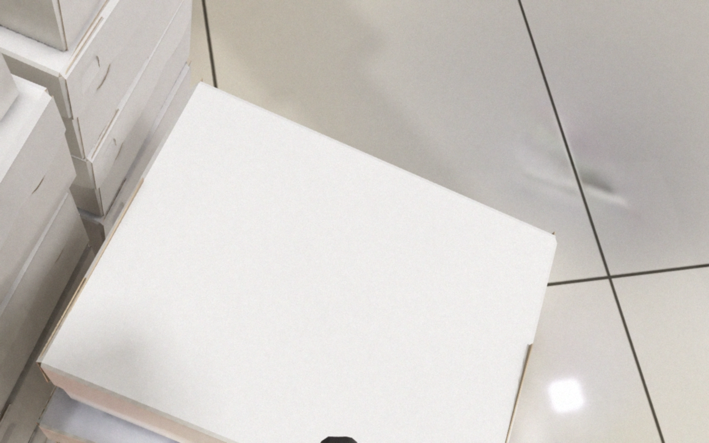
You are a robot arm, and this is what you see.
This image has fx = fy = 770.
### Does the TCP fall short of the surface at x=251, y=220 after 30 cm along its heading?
No.

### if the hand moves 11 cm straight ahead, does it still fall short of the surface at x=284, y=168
Yes.

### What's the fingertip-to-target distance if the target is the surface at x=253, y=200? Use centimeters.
15.4

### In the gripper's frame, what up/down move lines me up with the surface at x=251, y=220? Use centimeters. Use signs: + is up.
-3.3

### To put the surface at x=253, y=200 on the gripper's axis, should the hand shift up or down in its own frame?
down

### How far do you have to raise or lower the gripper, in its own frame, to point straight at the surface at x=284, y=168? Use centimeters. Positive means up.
-2.2

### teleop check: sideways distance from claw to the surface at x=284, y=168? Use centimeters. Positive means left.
2.4

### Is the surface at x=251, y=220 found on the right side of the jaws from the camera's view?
No.

